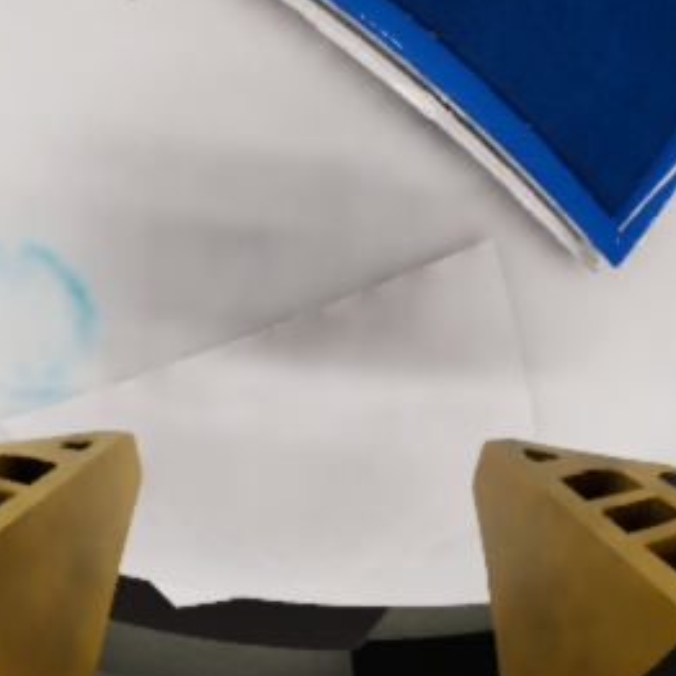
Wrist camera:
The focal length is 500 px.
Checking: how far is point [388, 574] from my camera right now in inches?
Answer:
6.8 inches.
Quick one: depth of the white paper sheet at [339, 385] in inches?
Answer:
4.8 inches.
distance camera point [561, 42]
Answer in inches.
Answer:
2.9 inches.
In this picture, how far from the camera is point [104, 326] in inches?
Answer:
4.4 inches.
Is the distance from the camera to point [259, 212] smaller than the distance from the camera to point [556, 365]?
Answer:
Yes.
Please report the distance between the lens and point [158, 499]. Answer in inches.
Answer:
5.6 inches.
